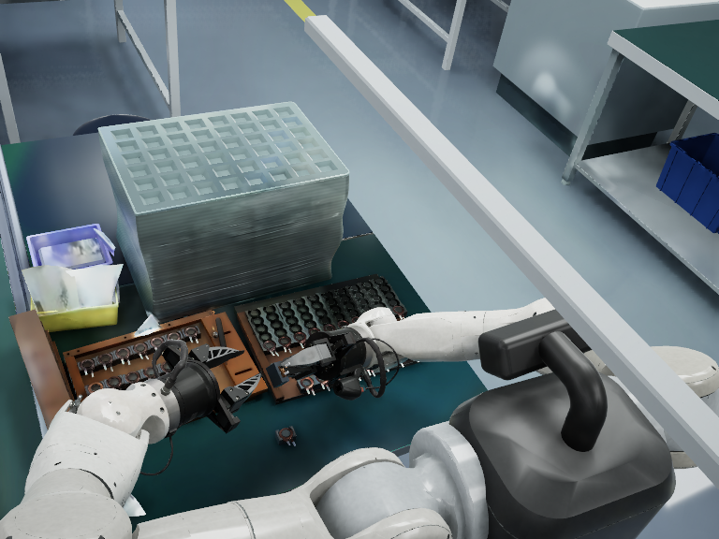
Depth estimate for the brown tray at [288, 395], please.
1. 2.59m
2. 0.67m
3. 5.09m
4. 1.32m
4
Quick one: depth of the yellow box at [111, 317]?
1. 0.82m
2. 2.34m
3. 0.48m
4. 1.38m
4
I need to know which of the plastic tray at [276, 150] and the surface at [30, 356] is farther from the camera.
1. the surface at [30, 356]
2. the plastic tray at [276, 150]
2
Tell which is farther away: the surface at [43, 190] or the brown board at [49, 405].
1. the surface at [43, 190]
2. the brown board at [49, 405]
1
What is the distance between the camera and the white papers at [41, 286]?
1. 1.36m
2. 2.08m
1
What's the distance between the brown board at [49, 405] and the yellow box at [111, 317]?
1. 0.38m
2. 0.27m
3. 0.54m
2
